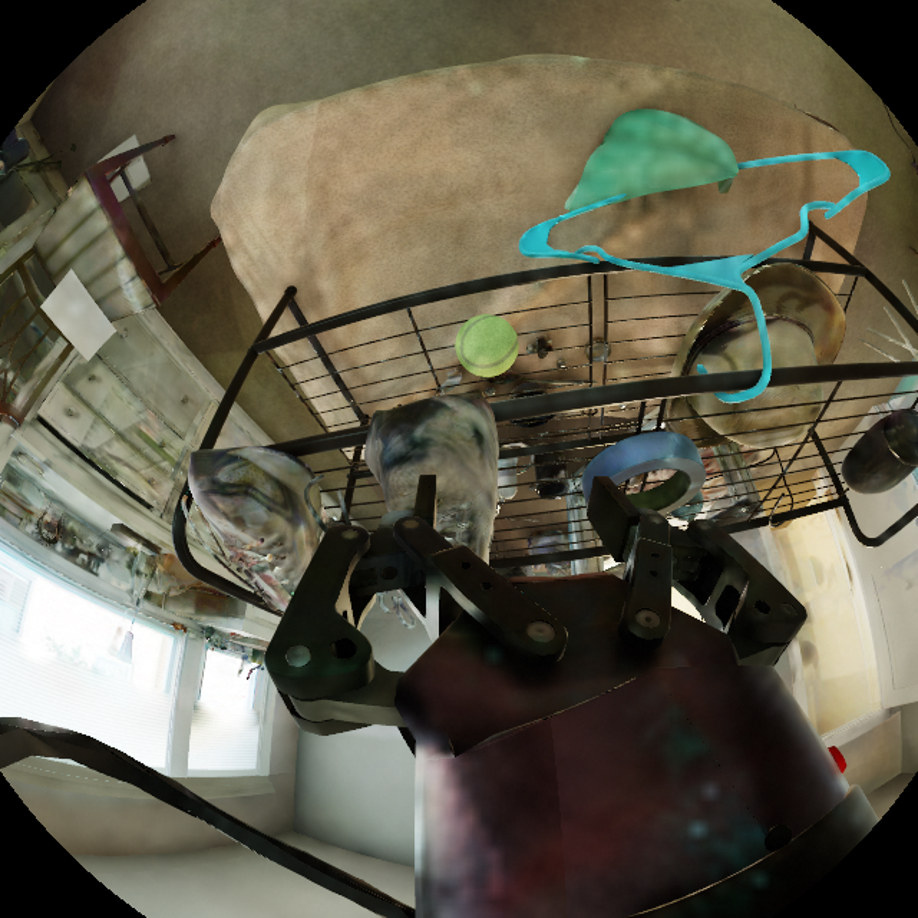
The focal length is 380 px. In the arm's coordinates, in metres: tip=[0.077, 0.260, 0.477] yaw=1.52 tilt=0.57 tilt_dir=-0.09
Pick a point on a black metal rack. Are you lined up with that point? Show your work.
Black metal rack: pixel (408, 301)
Spot straight below the gripper: (480, 210)
Error right in the image ≈ -0.074 m
Error up in the image ≈ -0.057 m
Image right, in the arm's axes = (cos(yaw), sin(yaw)) = (cos(1.52), sin(1.52)) = (0.051, 0.999)
Image up, in the arm's axes = (-sin(yaw), cos(yaw)) = (-0.999, 0.051)
Move = error right · image right + error up · image up = -0.074 · (0.051, 0.999) + (-0.057) · (-0.999, 0.051) = (0.053, -0.077) m
Goal = tip + move = (0.077, 0.260) + (0.053, -0.077) = (0.130, 0.183) m
Distance to move = √(0.053² + (-0.077)²) = 0.093 m
Lined up (within 0.02 m)? 0.093 ≥ 0.02, so no
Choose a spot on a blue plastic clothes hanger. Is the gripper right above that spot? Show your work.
Blue plastic clothes hanger: pixel (537, 244)
Spot straight below the gripper: (480, 210)
Error right in the image ≈ 0.062 m
Error up in the image ≈ -0.012 m
Image right, in the arm's axes = (cos(yaw), sin(yaw)) = (cos(1.52), sin(1.52)) = (0.051, 0.999)
Image up, in the arm's axes = (-sin(yaw), cos(yaw)) = (-0.999, 0.051)
Move = error right · image right + error up · image up = 0.062 · (0.051, 0.999) + (-0.012) · (-0.999, 0.051) = (0.015, 0.061) m
Goal = tip + move = (0.077, 0.260) + (0.015, 0.061) = (0.092, 0.321) m
Distance to move = √(0.015² + 0.061²) = 0.063 m
Lined up (within 0.02 m)? 0.063 ≥ 0.02, so no
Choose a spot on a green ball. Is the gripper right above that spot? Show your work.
Green ball: pixel (482, 337)
Spot straight below the gripper: (480, 210)
Error right in the image ≈ 0.000 m
Error up in the image ≈ -0.067 m
Image right, in the arm's axes = (cos(yaw), sin(yaw)) = (cos(1.52), sin(1.52)) = (0.051, 0.999)
Image up, in the arm's axes = (-sin(yaw), cos(yaw)) = (-0.999, 0.051)
Move = error right · image right + error up · image up = 0.000 · (0.051, 0.999) + (-0.067) · (-0.999, 0.051) = (0.067, -0.003) m
Goal = tip + move = (0.077, 0.260) + (0.067, -0.003) = (0.144, 0.257) m
Distance to move = √(0.067² + (-0.003)²) = 0.067 m
Lined up (within 0.02 m)? 0.067 ≥ 0.02, so no
